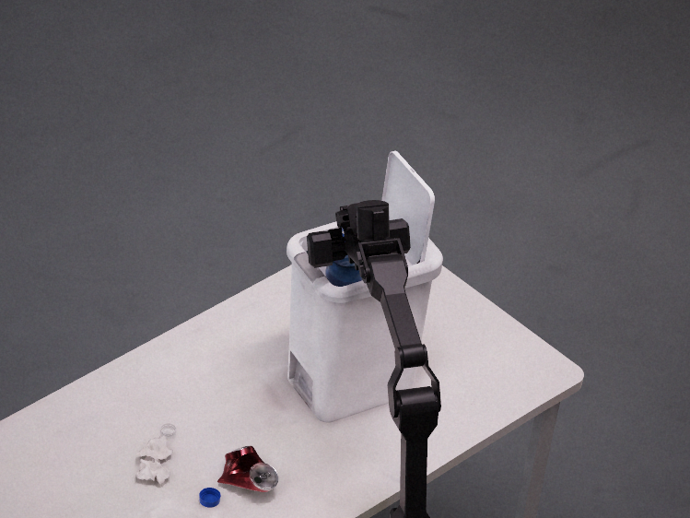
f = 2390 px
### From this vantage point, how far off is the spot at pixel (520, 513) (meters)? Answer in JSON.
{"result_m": 4.96}

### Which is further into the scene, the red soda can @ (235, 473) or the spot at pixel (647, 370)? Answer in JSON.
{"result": "spot at pixel (647, 370)"}

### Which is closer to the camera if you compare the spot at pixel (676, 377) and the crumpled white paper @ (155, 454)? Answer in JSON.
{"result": "crumpled white paper @ (155, 454)"}

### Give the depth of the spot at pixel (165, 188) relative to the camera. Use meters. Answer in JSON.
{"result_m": 6.30}

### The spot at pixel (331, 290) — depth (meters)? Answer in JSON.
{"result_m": 4.35}

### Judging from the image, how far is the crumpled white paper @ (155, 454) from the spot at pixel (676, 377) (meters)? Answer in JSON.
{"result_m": 1.85}

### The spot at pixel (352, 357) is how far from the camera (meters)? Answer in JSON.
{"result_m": 4.48}

